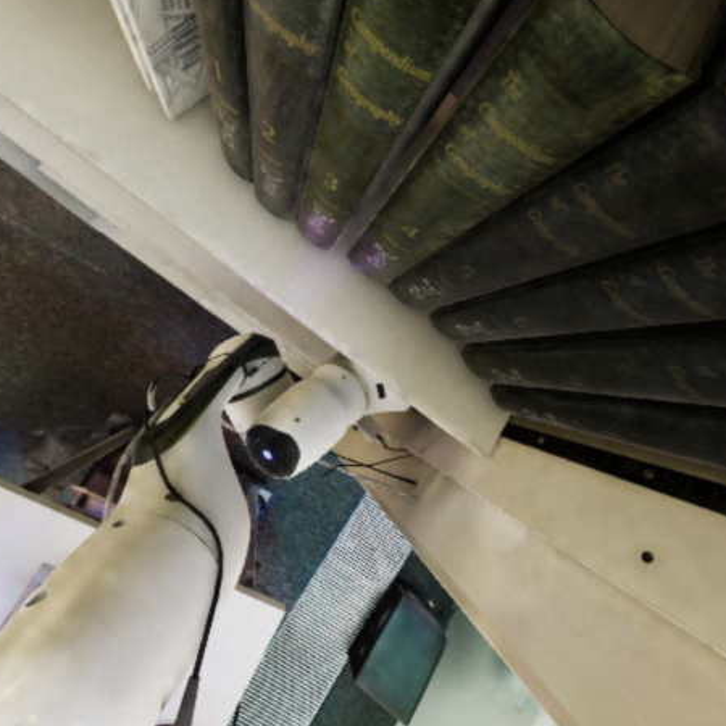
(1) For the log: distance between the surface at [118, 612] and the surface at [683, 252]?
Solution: 32.3 cm.
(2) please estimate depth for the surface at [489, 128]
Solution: 13.8 cm.
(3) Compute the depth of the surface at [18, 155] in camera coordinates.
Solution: 82.1 cm.
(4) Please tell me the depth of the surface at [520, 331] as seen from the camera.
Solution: 28.3 cm.
